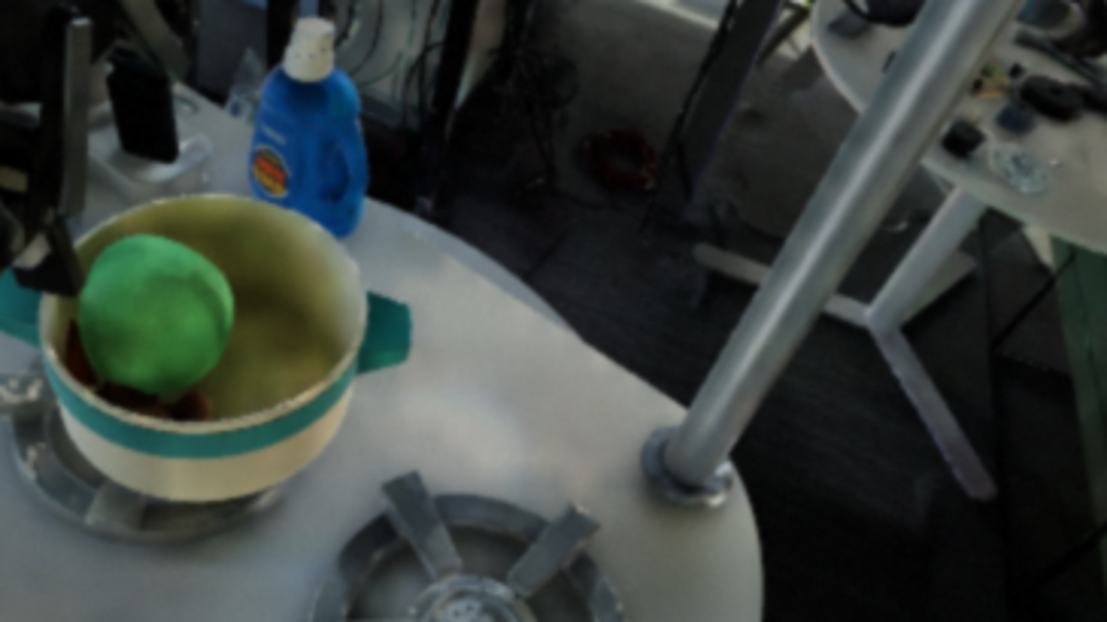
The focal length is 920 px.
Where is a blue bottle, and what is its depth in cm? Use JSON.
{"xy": [304, 119], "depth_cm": 45.5}
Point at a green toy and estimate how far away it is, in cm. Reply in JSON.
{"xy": [147, 283], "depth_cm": 35.9}
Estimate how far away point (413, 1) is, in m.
2.029
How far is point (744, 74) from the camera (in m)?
2.013
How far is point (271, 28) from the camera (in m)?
2.037
